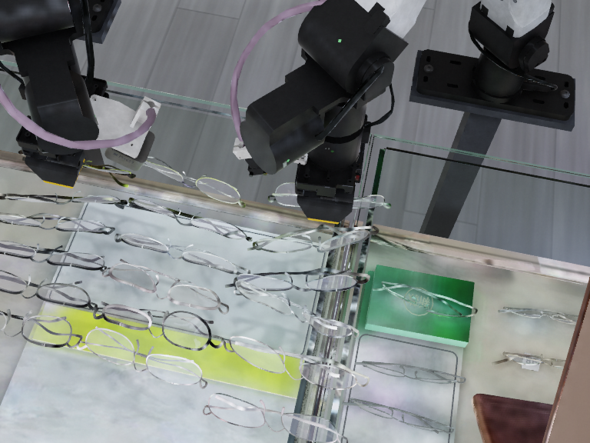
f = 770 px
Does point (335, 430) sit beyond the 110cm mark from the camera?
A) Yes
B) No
B
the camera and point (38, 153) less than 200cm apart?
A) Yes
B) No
A
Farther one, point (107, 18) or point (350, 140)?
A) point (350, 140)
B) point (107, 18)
B
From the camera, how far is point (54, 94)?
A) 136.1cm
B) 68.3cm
B
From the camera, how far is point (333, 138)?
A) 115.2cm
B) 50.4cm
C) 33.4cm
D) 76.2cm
D
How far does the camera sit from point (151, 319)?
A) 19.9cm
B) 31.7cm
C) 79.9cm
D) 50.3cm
C
